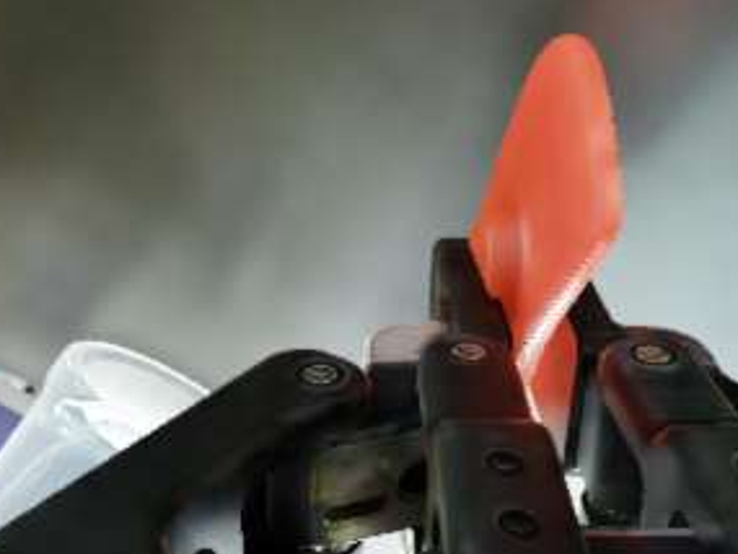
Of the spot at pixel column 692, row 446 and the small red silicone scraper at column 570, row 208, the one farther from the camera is the small red silicone scraper at column 570, row 208.
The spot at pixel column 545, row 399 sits 15.5 centimetres from the camera.
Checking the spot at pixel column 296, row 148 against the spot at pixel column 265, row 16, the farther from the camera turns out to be the spot at pixel column 296, row 148.
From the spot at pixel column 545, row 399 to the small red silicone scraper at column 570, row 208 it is 4.2 centimetres.
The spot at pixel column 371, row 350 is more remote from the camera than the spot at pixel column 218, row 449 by 3.2 centimetres.
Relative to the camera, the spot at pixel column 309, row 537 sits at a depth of 12.4 centimetres.
